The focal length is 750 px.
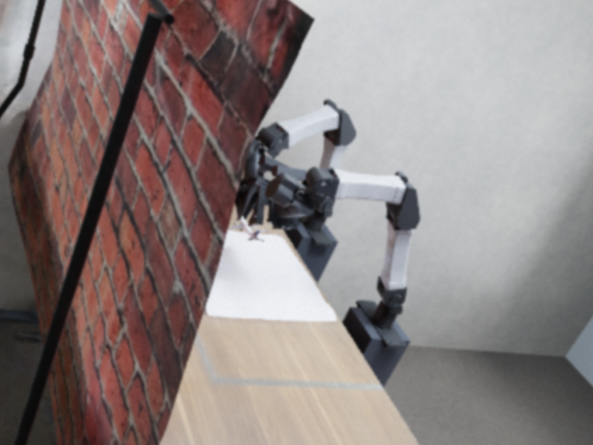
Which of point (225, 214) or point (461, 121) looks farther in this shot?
point (461, 121)

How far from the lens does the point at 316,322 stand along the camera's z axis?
199.5 centimetres

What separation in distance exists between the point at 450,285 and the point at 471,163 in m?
0.702

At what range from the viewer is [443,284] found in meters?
3.687

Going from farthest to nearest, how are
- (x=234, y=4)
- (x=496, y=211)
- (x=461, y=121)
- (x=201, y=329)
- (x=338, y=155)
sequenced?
(x=496, y=211) → (x=461, y=121) → (x=338, y=155) → (x=201, y=329) → (x=234, y=4)

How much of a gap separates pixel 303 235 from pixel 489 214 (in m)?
1.430

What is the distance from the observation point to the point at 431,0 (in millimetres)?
2791

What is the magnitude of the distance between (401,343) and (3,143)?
4.771 ft

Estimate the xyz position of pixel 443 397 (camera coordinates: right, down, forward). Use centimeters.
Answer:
(71.0, 84.4, 355.1)

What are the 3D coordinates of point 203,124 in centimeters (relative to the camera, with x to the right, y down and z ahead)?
(-13.1, -14.0, 107.2)

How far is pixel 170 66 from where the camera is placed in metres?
1.205

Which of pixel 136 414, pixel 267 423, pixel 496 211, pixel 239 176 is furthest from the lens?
pixel 496 211

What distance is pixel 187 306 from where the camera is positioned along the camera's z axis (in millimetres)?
1055

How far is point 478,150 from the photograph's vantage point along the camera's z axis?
3.289 meters

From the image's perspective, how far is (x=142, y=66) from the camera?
1093 mm

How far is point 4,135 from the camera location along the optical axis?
248.0 centimetres

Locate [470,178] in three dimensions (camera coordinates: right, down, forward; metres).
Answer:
(0.788, -0.196, 3.362)

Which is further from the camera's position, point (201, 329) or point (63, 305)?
point (201, 329)

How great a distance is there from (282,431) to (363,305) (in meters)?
0.675

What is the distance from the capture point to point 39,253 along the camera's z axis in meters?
1.994

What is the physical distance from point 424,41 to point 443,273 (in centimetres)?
123.6

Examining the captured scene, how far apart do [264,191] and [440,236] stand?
5.795ft
